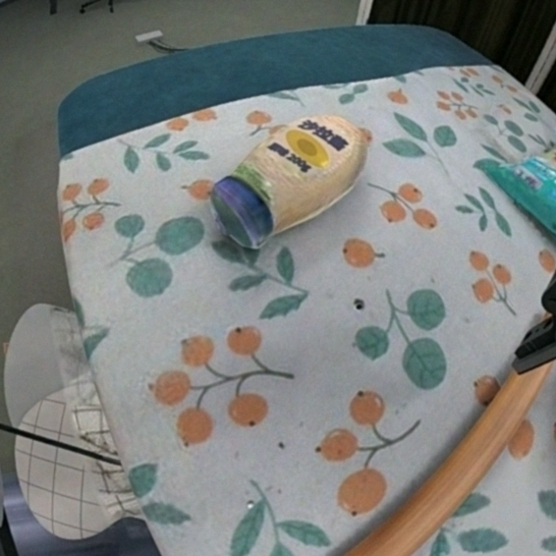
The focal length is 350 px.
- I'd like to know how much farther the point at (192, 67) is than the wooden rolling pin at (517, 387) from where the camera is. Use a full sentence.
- The front-to-back separation from the wooden rolling pin at (517, 387) back to the point at (192, 67) is 6.7 inches.
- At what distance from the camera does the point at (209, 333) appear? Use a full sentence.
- The z-distance from the camera to the point at (209, 333) is 8.2 inches.
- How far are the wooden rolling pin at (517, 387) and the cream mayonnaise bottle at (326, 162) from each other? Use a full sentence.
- The 3D distance between the wooden rolling pin at (517, 387) and the cream mayonnaise bottle at (326, 162) comes to 7.9 inches.
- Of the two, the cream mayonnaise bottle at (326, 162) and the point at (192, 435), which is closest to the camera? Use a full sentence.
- In the comparison between the cream mayonnaise bottle at (326, 162) and the point at (192, 435), the closer to the camera is the point at (192, 435).
